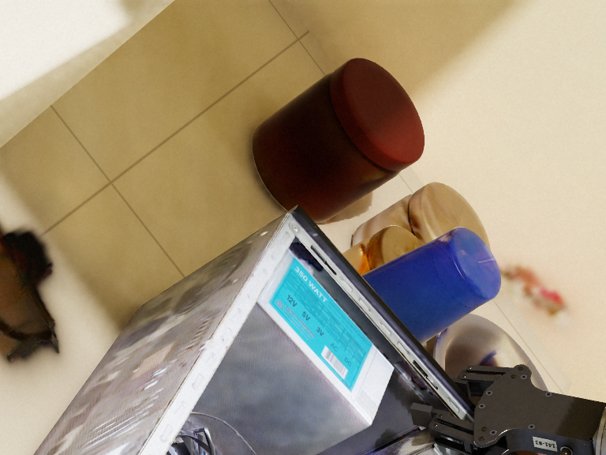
what is distance between the dark red tin at [323, 162] and pixel [84, 69]
[1] 38 cm
[2] 23 cm
[3] 15 cm
Answer: 1
Please report the distance between the lens and pixel [372, 291].
[1] 53 cm
[2] 105 cm
Answer: 2
Looking at this photo, is the dark red tin at [323, 162] or pixel [326, 429] farther from where the picture was taken?
[1] pixel [326, 429]
[2] the dark red tin at [323, 162]
Answer: 2
I'm wondering how far pixel [372, 291] is from pixel [23, 8].
[1] 65 cm
[2] 37 cm
Answer: 2
What distance is pixel [223, 400] from the camera at?
[1] 160 cm
[2] 103 cm
[3] 66 cm
Answer: 2
Can you tell how far pixel [23, 8] is from the camera?
[1] 82 cm
[2] 289 cm
[3] 154 cm
[4] 544 cm
Answer: 1
Based on this photo, what's the distance between pixel [326, 429] and pixel [353, 326]?
[1] 8 cm
[2] 2 cm
[3] 4 cm
Answer: 1
Of the two, pixel [84, 69] and pixel [375, 422], which one is farther back?
[1] pixel [375, 422]
[2] pixel [84, 69]
Answer: 1
